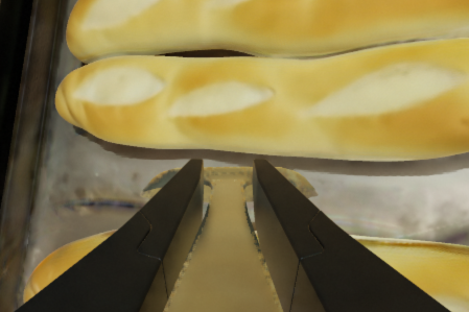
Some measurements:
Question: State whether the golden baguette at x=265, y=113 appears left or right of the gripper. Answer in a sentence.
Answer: Compared with the jaws, the golden baguette at x=265, y=113 is off to the right.

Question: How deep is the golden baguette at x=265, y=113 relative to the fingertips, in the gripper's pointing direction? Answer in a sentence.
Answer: Measured along the approach axis, the fingertips are short of the golden baguette at x=265, y=113 by 12.1 cm.

